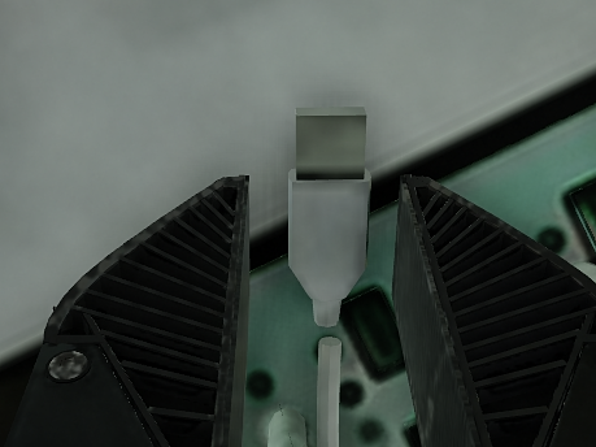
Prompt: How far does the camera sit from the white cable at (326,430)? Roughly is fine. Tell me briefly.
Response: 0.14 m.

